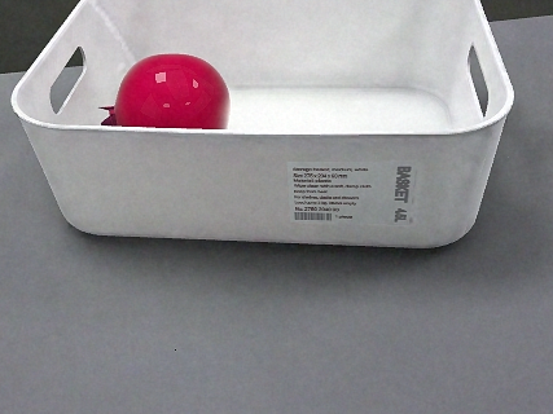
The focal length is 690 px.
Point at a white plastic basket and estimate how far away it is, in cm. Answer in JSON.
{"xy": [377, 152], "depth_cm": 34.8}
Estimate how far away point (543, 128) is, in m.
0.490
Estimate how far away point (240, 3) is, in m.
0.524
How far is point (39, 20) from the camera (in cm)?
79.3
